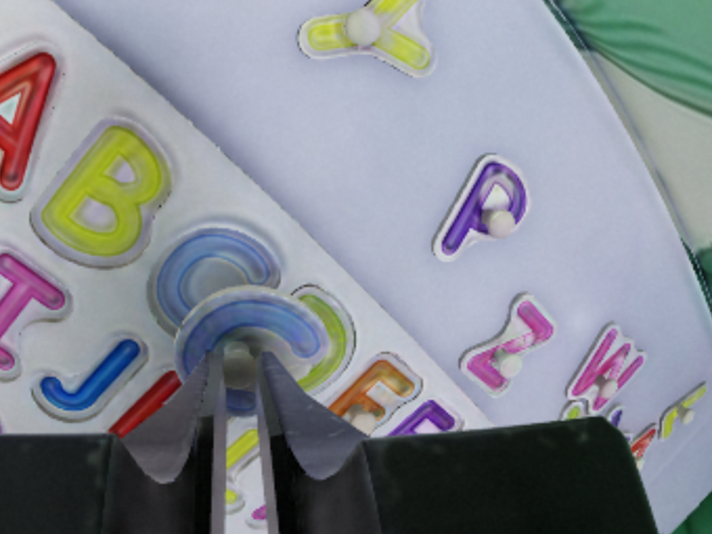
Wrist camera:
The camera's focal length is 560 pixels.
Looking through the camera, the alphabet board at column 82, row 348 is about 17 cm away.
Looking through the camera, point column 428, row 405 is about 23 cm away.
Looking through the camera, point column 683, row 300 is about 28 cm away.
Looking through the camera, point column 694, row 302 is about 28 cm away.
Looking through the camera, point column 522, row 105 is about 20 cm away.
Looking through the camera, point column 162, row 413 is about 9 cm away.
